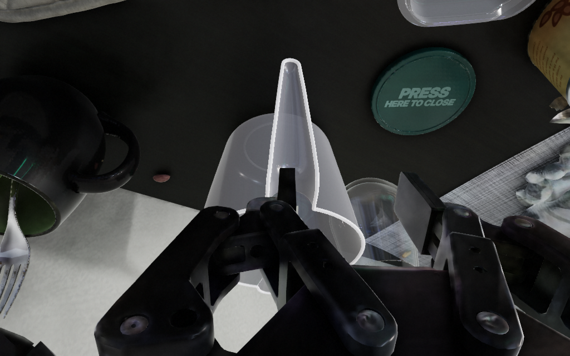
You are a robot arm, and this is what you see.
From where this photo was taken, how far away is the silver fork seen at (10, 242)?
272 mm
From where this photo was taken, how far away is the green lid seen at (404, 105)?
309 mm
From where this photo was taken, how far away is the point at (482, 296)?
79 mm
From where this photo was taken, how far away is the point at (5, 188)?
300 mm
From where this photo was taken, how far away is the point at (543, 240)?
109 mm
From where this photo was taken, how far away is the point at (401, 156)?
367 mm
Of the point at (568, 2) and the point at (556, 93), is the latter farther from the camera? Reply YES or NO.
YES
